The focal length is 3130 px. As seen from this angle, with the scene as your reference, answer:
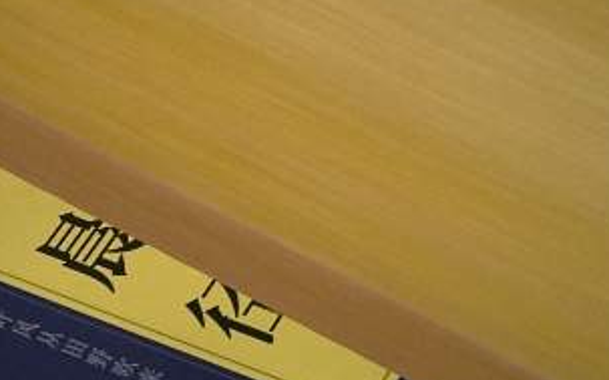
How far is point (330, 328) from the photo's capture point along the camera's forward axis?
37.8 centimetres

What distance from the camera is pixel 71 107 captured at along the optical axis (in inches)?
15.32

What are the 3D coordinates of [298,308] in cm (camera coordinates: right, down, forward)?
(-0.1, 1.4, 37.9)

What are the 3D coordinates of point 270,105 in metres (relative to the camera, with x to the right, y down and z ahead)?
(-0.004, -0.011, 0.394)

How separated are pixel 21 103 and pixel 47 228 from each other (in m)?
0.165

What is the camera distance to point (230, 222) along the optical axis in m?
0.378

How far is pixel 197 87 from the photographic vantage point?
39.5 centimetres

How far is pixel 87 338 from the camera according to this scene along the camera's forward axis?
0.533m

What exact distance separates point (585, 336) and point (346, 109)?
0.047 meters

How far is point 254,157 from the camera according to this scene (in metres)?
0.386

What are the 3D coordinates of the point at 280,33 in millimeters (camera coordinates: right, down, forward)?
(-3, -20, 405)

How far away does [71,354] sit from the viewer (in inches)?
20.84

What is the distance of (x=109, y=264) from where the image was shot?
547 mm

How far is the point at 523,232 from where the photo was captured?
382 mm
